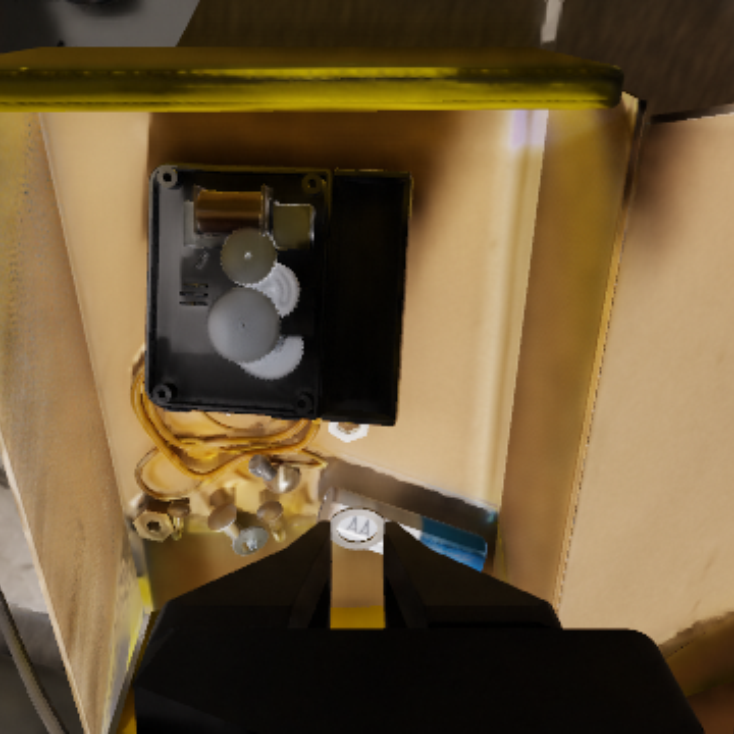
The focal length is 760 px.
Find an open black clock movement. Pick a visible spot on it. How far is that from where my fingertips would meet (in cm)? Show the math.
Where the fingertips would meet: pixel (357, 545), depth ≈ 18.5 cm
Open black clock movement: pixel (343, 243), depth ≈ 17.0 cm
Ahead = object depth - fingertip depth = 17.0 - 18.5 = -1.5 cm
Right of the fingertips ≈ -0.3 cm
Down from the fingertips ≈ -7.1 cm
Distance = √(ahead² + right² + down²) = √((-1.5)² + (-0.3)² + (-7.1)²) = 7.3 cm
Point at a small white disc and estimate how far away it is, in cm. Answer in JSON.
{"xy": [353, 512], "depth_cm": 17.7}
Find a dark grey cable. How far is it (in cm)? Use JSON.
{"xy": [21, 655], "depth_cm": 20.8}
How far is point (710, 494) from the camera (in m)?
0.179
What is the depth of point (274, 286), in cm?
16.6
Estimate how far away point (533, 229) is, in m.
0.187
